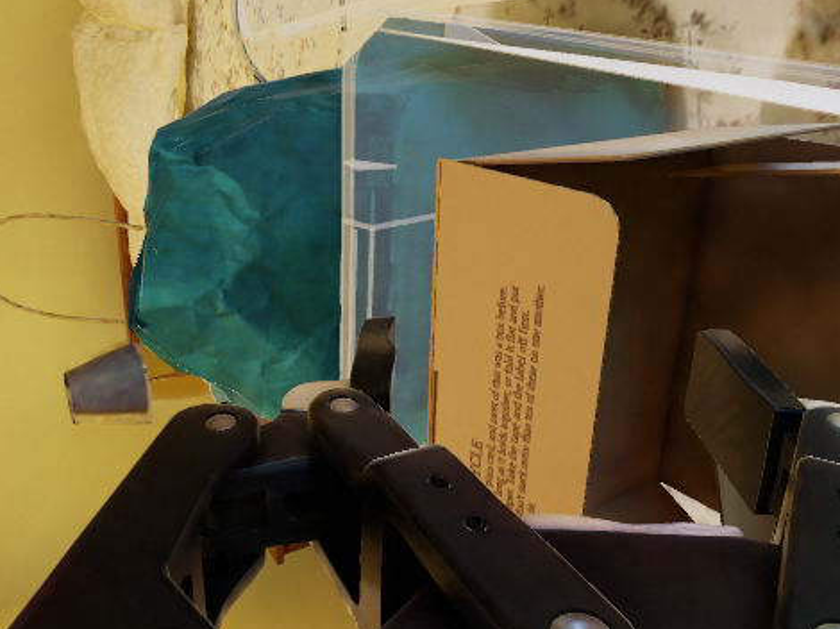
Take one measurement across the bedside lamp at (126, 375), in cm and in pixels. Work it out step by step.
Real span ~ 21.2 cm
Opposite edges: (126, 344), (126, 425)
Apparent span = 425 - 344 = 81 px
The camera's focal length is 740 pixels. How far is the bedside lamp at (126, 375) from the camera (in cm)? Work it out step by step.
Distance = focal length * real span / apparent span = 740 * 21.2 / 81 = 193.7 cm
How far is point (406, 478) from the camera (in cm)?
9.3
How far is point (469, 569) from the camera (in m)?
0.078
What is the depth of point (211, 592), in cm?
11.0
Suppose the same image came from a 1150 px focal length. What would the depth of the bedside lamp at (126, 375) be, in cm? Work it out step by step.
Distance = focal length * real span / apparent span = 1150 * 21.2 / 81 = 301.0 cm
